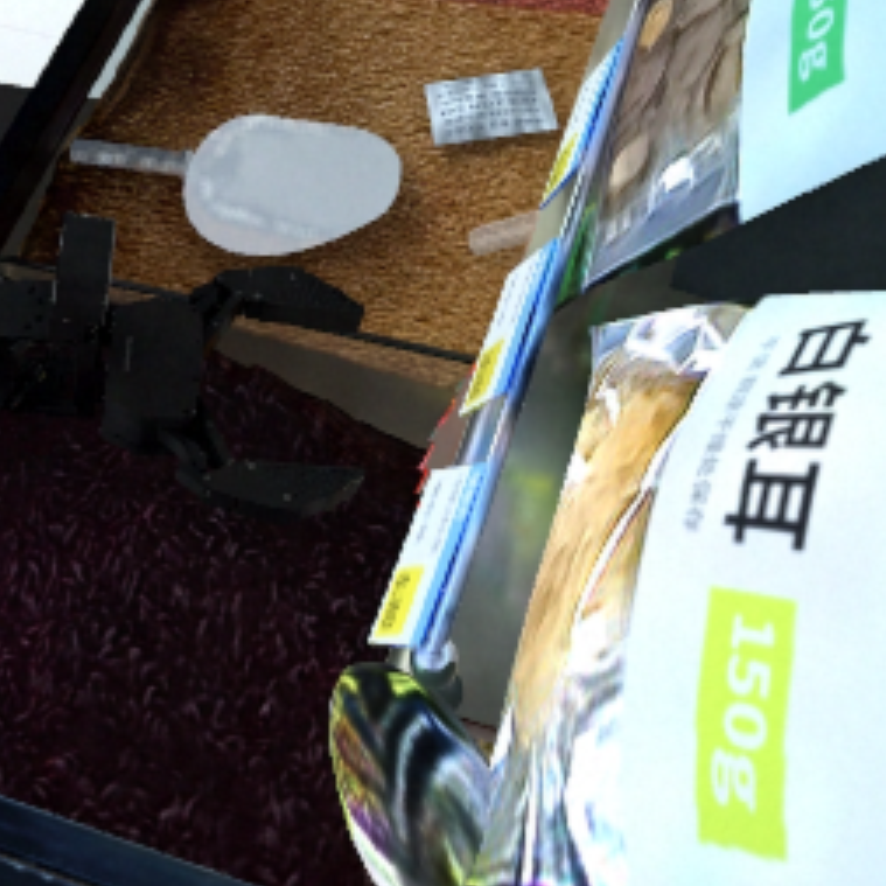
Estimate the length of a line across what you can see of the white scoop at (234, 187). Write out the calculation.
Physical size ≈ 10.8 cm
Edge pixels: (234, 119), (234, 251)
Size in the image = 251 - 119 = 132 px
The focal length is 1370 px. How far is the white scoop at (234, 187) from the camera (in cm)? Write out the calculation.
Depth = focal length * physical size / size in the image = 1370 * 10.8 / 132 = 112.1 cm
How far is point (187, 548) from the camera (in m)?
1.01
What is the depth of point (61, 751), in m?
0.93
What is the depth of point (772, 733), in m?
0.32
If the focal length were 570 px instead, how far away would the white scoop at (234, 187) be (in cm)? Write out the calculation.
Depth = focal length * physical size / size in the image = 570 * 10.8 / 132 = 46.6 cm
